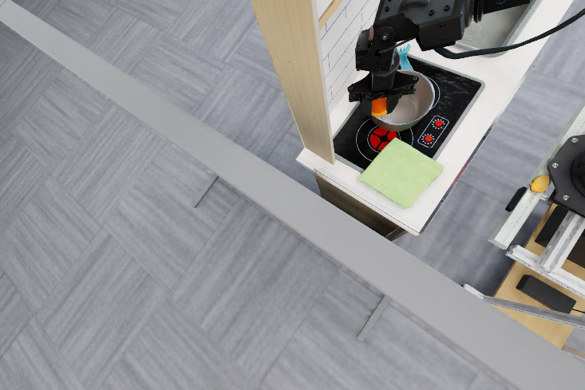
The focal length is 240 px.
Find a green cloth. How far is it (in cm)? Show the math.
Location: (405, 172)
Edges: (376, 156), (426, 188)
Apparent size = √((426 − 376)² + (188 − 156)²) = 59 px
Real size ≈ 10.8 cm
Depth = focal length × real size / apparent size = 240 × 10.8 / 59 = 43.9 cm
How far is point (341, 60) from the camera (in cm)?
43.1
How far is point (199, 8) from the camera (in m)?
1.622
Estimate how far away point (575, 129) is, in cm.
41.7
